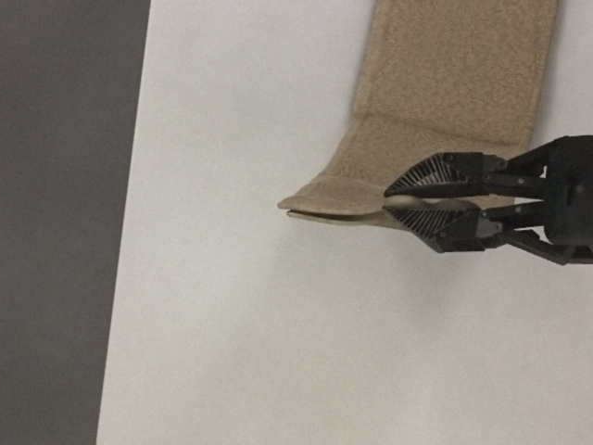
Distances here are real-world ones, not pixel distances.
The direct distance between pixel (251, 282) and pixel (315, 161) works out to 0.4 feet.
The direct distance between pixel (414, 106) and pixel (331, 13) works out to 0.4 feet.
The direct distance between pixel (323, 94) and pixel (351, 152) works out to 0.5 feet.
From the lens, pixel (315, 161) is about 6.4 feet away.
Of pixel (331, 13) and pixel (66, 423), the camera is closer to pixel (331, 13).
